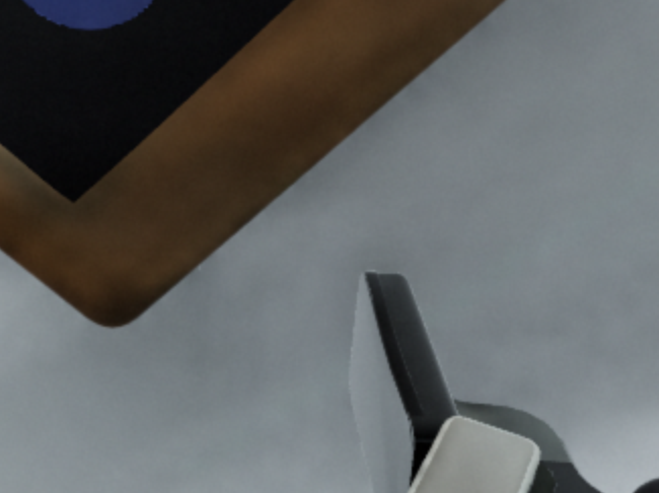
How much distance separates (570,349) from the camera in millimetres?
232

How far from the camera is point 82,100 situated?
15.0 centimetres

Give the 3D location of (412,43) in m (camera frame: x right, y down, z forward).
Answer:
(0.011, -0.027, 0.152)

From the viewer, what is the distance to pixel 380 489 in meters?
0.149

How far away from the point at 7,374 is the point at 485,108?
104mm

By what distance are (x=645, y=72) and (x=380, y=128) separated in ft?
0.150

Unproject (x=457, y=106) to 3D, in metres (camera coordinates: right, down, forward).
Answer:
(0.022, -0.024, 0.203)

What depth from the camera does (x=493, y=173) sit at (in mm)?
210

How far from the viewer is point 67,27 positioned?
14.5cm

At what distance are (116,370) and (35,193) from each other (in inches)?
2.90

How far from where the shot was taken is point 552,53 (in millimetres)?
200

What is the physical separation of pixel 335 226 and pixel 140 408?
2.19 inches

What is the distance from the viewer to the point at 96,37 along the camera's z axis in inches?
5.74

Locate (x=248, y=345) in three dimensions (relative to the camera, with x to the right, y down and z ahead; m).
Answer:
(-0.016, 0.019, 0.223)

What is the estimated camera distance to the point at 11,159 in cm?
15.3

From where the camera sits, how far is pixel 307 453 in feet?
0.783
